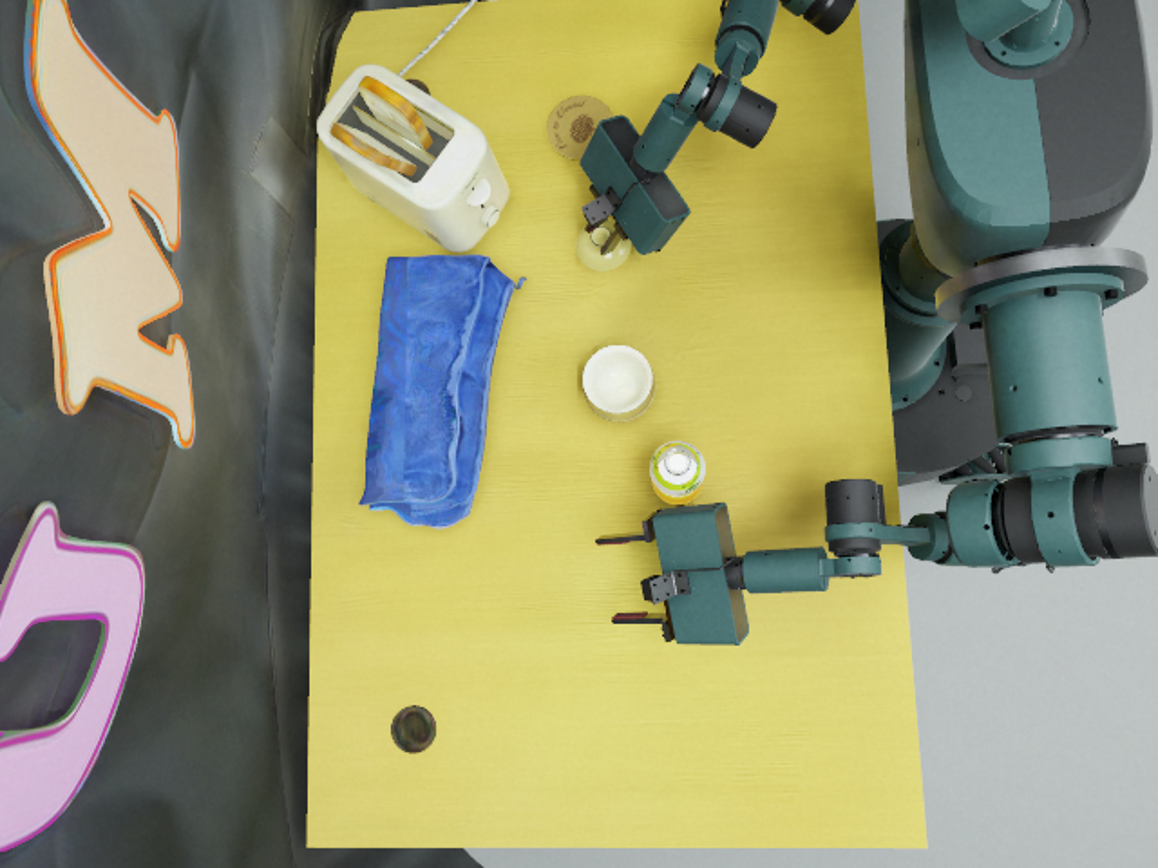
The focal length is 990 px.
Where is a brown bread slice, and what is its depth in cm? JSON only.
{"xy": [370, 147], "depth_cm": 120.4}
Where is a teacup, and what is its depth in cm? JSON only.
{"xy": [628, 377], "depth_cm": 132.8}
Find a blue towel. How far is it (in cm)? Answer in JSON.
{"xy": [427, 409], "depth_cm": 131.8}
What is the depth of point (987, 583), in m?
1.961
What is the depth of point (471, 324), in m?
1.339
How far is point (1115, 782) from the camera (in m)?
1.879
